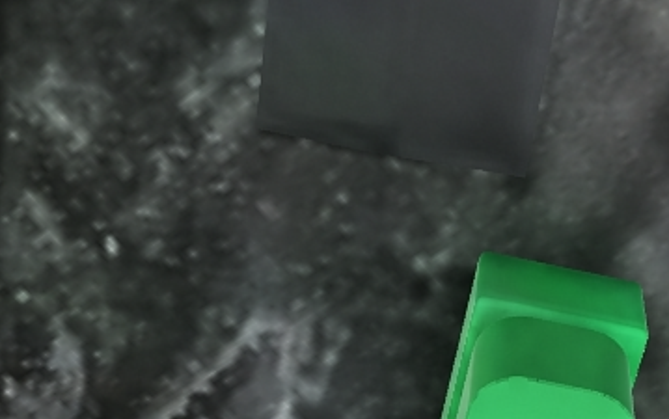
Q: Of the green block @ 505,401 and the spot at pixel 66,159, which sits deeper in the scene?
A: spot at pixel 66,159
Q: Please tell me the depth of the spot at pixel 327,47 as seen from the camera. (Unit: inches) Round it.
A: 9
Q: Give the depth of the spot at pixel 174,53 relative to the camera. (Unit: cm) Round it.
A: 24
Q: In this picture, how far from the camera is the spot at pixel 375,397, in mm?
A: 265
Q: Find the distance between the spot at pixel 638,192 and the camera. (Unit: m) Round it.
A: 0.24
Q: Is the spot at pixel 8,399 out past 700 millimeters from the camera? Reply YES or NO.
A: NO
